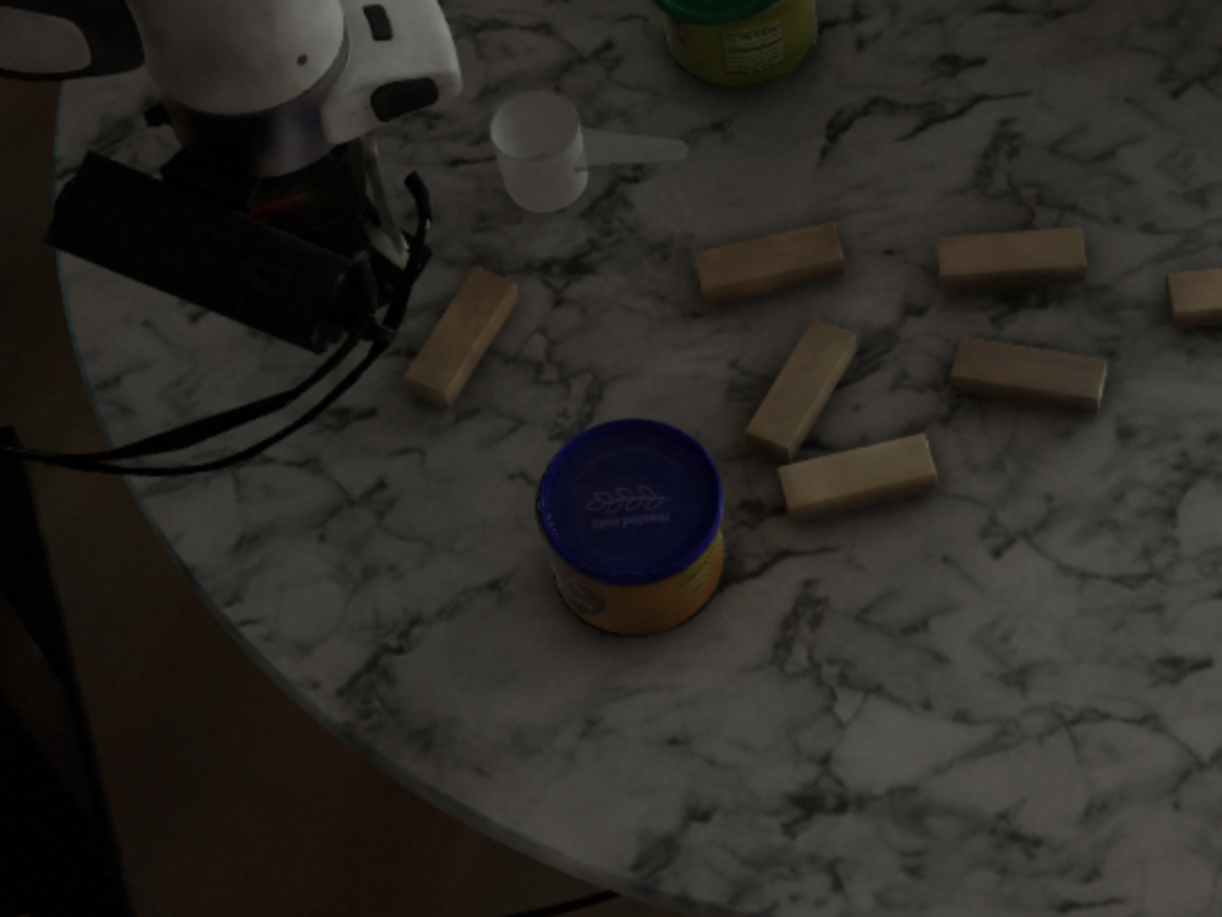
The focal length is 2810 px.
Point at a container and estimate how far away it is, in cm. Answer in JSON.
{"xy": [640, 491], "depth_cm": 132.5}
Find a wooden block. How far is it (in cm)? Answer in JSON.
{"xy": [455, 337], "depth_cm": 143.7}
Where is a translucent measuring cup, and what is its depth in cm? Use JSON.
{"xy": [534, 166], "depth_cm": 145.4}
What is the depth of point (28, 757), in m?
1.914
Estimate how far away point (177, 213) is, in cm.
122.8
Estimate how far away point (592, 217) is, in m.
1.491
